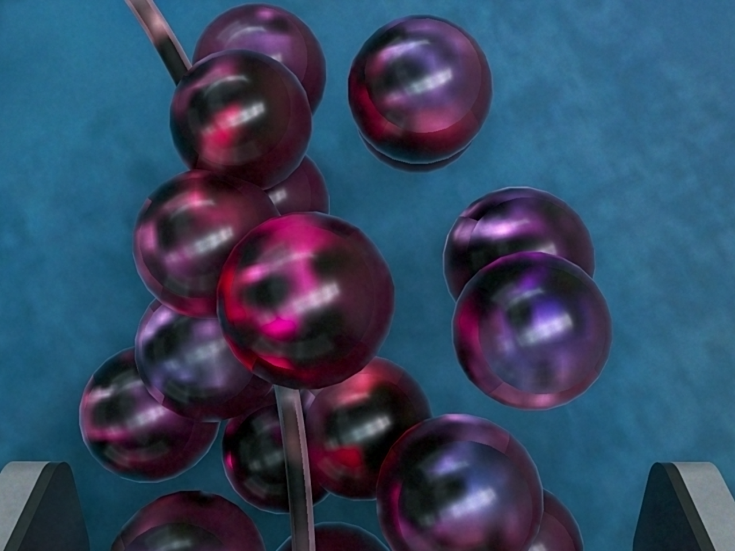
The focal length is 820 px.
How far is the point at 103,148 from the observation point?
17.9 cm

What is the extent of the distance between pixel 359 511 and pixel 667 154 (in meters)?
0.101

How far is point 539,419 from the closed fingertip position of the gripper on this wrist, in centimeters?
6.9

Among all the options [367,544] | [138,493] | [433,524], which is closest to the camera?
[433,524]

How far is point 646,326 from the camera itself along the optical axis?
0.175 metres

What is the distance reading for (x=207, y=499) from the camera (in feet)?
0.314

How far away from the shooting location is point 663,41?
0.180m

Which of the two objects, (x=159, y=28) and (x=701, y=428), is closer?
(x=159, y=28)

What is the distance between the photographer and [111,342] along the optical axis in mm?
175

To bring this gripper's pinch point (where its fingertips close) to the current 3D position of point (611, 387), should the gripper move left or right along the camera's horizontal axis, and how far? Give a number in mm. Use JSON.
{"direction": "right", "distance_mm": 52}

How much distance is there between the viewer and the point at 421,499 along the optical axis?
0.091 m

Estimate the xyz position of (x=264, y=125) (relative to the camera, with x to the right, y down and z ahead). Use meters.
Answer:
(-0.012, -0.018, 0.097)

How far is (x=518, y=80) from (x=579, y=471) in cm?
8.5

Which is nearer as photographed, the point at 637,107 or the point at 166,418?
the point at 166,418

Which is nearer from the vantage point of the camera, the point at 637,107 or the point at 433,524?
the point at 433,524

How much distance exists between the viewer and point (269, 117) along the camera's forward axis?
0.097 meters

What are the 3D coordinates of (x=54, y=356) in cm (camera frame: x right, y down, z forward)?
(-6.6, 1.7, 17.5)

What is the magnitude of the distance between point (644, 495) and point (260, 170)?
6.7 centimetres

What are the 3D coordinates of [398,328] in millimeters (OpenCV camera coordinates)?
(7, 11, 175)

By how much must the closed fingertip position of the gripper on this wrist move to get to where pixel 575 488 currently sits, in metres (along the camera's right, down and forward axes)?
(0.044, 0.014, 0.057)

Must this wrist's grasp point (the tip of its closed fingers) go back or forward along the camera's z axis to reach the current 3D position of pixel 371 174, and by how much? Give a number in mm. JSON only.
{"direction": "forward", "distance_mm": 63}

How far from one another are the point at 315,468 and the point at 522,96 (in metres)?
0.104

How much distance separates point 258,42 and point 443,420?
0.056 m

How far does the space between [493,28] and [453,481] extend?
12.0cm

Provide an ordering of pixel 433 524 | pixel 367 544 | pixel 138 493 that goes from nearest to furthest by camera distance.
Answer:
pixel 433 524 → pixel 367 544 → pixel 138 493

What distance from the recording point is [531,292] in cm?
9.1

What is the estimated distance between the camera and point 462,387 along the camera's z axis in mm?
174
